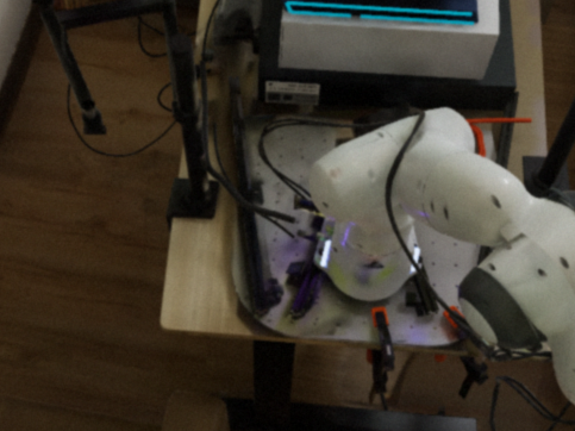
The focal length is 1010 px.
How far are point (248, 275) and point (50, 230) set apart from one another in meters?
1.10

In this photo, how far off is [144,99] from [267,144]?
111.1 cm

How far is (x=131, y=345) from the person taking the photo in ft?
8.40

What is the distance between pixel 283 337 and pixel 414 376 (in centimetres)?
89.8

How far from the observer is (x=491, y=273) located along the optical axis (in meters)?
1.18

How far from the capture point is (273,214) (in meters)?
1.73

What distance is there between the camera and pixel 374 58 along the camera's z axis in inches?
72.88

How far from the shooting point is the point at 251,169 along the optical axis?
1.87m

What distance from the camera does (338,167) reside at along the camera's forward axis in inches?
55.35

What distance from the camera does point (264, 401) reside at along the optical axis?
2222 millimetres

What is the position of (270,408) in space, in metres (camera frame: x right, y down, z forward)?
(-0.038, 0.439, 2.266)

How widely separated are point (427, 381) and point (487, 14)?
1.07 meters

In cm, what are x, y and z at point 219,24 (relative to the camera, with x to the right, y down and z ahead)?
(-13.5, -37.8, 200.5)

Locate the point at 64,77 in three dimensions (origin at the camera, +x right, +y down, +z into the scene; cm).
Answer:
(-65.5, -40.4, 295.1)

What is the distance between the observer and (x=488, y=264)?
1.19 meters

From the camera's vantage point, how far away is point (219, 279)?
178.3 centimetres
